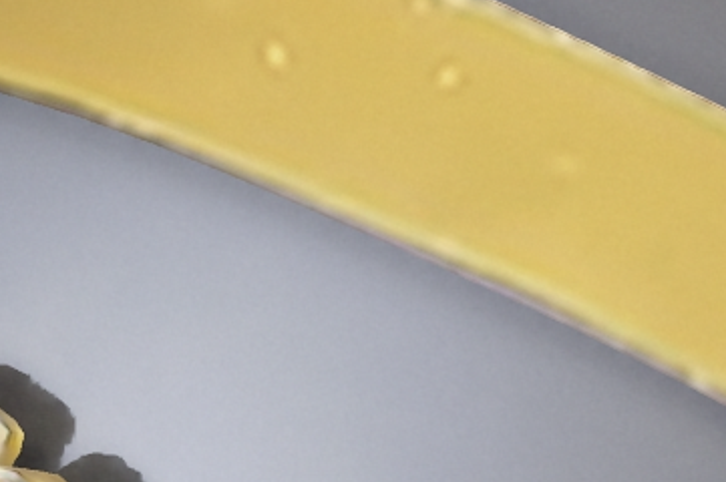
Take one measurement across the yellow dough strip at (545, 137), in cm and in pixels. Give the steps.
Physical size ≈ 2.9 cm
Edge pixels: (479, 284), (588, 42)
Size in the image = √((588 - 479)² + (284 - 42)²) = 265 px
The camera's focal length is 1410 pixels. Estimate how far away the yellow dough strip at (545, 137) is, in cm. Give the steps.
Distance = focal length × physical size / size in the image = 1410 × 2.9 / 265 = 15.4 cm
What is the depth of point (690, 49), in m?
0.15
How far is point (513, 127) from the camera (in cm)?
14.9
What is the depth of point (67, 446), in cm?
14.7
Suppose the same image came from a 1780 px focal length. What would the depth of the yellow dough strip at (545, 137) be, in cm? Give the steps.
Distance = focal length × physical size / size in the image = 1780 × 2.9 / 265 = 19.5 cm
